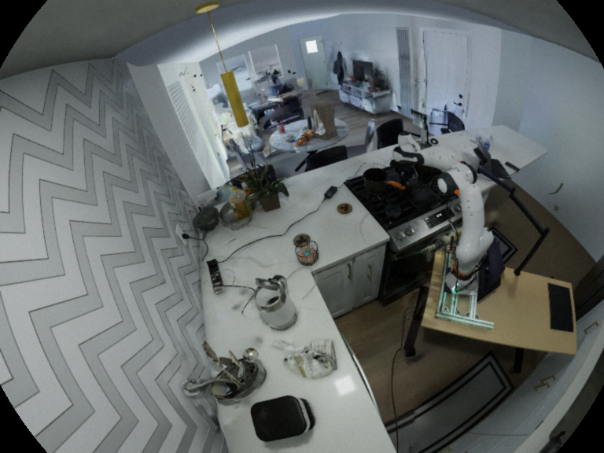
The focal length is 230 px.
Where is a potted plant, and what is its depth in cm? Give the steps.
Pixel: (268, 195)
Edge pixels: (244, 170), (279, 198)
Size in the image = √((279 − 244)² + (198 − 170)²) = 45 px
Real size ≈ 29.8 cm
Depth = focal length × real size ÷ size in the image = 230 × 29.8 ÷ 45 = 152.3 cm
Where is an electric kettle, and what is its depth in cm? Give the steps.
Pixel: (284, 311)
Edge pixels: (257, 308), (289, 296)
Size in the image = √((289 − 257)² + (308 − 296)²) = 34 px
Real size ≈ 14.2 cm
Depth = focal length × real size ÷ size in the image = 230 × 14.2 ÷ 34 = 96.1 cm
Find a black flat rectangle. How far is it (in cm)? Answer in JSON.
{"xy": [556, 294], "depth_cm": 84.4}
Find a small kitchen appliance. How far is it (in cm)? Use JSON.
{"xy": [280, 425], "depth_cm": 53.4}
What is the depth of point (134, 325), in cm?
56.9
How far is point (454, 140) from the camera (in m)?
1.94
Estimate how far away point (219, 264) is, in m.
1.38
